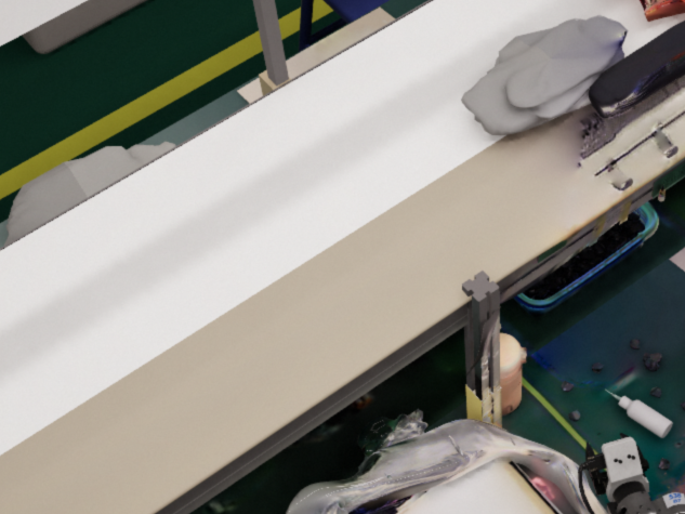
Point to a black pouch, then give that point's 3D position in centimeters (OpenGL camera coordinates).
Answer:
[660,62], at (48.8, 30.0, -221.2)

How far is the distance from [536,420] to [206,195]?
26.24 inches

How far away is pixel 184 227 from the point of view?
7.171 ft

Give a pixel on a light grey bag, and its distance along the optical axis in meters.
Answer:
(517, 87), 2.185 meters

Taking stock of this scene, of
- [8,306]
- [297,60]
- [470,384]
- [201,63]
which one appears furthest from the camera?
[201,63]

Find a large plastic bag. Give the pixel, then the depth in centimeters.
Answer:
[436, 460], 224.6 centimeters

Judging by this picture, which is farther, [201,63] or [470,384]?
[201,63]

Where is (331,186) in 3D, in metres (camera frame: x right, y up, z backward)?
(-0.016, 0.105, -2.199)

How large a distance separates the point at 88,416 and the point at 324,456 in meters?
0.537

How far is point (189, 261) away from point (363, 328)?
28.2cm

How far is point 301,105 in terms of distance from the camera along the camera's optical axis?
7.596ft

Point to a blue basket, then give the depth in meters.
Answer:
(651, 221), 2.538 meters

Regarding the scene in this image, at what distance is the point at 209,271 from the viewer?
2127 mm

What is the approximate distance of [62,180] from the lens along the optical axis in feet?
8.846

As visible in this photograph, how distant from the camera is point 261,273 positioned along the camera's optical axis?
2.111 meters

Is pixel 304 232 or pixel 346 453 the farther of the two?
pixel 346 453

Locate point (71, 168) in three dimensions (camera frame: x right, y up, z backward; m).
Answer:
(-0.490, 0.161, -2.713)

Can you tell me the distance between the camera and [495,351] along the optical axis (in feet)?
7.176

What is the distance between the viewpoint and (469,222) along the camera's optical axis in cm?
212.3

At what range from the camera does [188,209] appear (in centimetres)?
220.8

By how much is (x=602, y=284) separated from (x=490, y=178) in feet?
1.628
